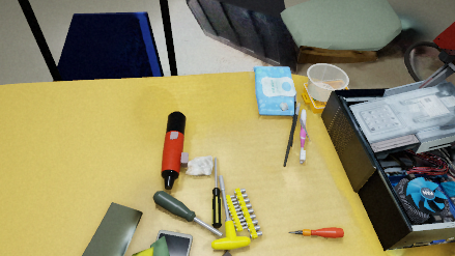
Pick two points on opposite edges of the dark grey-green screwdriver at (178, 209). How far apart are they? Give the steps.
True span ≈ 15.6 cm
Opposite edges: (154, 194), (221, 235)
Span in the image = sqrt((221 - 154)^2 + (235 - 194)^2) = 79 px
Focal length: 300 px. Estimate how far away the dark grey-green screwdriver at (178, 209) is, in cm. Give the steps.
Depth = focal length * true span / span in the image = 300 * 15.6 / 79 = 59.2 cm
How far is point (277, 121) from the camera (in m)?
0.804
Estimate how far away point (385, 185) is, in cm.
58.9
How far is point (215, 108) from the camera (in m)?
0.816
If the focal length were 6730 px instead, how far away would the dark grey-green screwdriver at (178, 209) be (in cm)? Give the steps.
Depth = focal length * true span / span in the image = 6730 * 15.6 / 79 = 1329.0 cm
